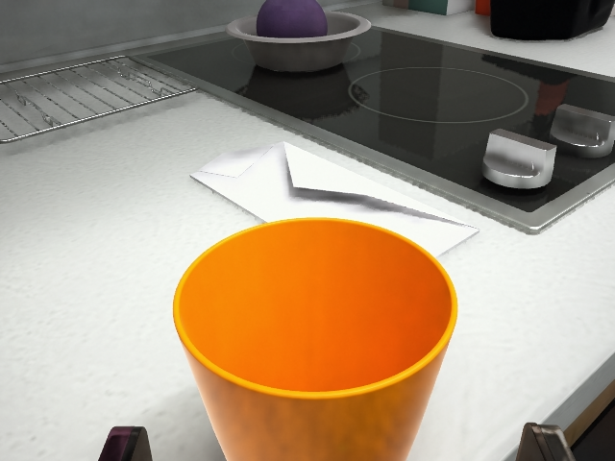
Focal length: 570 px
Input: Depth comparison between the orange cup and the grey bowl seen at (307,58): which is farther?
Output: grey bowl
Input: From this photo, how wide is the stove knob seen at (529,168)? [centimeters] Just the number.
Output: 4.2
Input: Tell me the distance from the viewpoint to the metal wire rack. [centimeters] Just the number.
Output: 54.9
